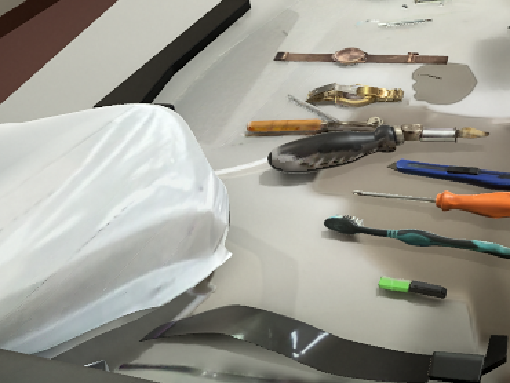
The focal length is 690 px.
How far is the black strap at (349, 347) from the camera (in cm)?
53.0
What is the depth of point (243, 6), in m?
1.041
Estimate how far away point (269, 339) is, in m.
0.525
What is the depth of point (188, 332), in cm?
54.0
